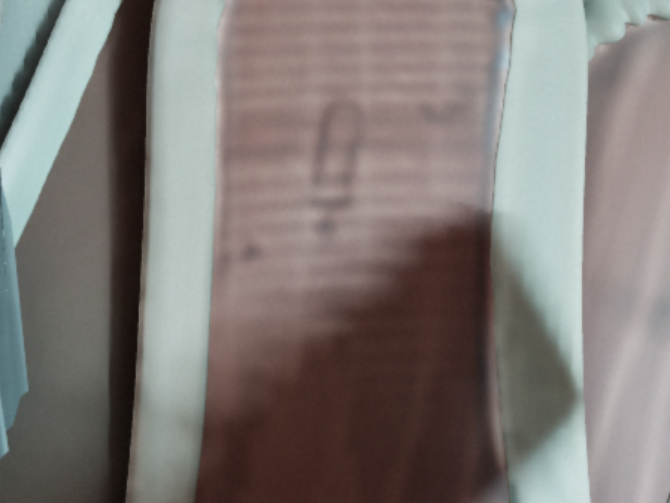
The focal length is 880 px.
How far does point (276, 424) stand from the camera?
0.10m

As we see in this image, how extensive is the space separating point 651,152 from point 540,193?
0.88 inches

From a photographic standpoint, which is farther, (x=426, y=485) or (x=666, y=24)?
(x=666, y=24)

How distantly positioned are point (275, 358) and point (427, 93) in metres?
0.04

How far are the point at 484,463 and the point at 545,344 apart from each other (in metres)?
0.01

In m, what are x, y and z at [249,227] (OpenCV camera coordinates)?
(-0.010, -0.003, 0.105)

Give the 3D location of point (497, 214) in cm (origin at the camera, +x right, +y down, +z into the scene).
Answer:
(1.9, -0.4, 10.6)

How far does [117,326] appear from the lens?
0.11m

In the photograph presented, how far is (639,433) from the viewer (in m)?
0.12

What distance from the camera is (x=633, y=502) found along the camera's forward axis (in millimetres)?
114

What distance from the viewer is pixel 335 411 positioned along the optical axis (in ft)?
0.33

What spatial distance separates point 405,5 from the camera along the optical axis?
0.11m

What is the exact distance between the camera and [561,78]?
0.366ft

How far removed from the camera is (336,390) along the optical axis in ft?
0.33

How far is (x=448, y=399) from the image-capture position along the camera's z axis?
10.1 cm

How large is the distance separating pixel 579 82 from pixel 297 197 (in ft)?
0.13

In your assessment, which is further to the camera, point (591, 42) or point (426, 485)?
point (591, 42)

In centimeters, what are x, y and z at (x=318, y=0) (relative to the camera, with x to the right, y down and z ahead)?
(-0.2, -3.1, 11.1)

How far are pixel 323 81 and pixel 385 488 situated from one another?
1.92 inches

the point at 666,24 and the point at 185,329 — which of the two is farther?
the point at 666,24
